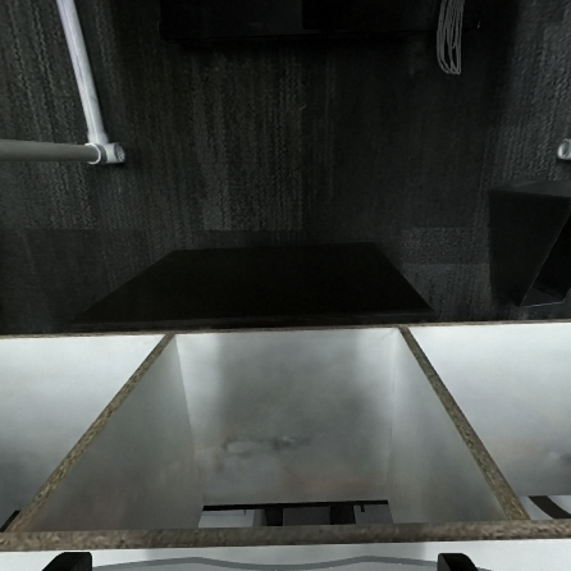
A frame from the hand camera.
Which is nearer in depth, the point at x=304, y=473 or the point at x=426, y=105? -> the point at x=304, y=473
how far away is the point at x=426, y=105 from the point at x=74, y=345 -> about 82.3 cm
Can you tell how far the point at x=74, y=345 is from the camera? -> about 50.9 cm
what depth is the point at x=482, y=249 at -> about 93.2 cm
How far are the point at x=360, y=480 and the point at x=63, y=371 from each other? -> about 45.3 cm
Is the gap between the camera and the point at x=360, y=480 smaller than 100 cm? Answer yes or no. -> yes
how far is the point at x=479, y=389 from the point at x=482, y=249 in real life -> about 53.3 cm
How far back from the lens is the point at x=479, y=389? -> about 50.5 cm
